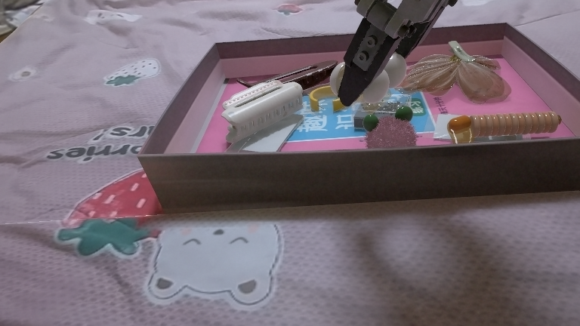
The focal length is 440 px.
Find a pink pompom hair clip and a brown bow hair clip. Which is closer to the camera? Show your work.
Pink pompom hair clip: pixel (384, 133), depth ≈ 31.1 cm
Brown bow hair clip: pixel (429, 75), depth ≈ 39.9 cm
Comparison: 31.1 < 39.9
Answer: pink pompom hair clip
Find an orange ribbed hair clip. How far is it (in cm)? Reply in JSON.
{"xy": [513, 124], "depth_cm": 32.0}
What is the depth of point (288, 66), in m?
0.497
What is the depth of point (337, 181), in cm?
29.3
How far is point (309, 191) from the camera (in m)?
0.301
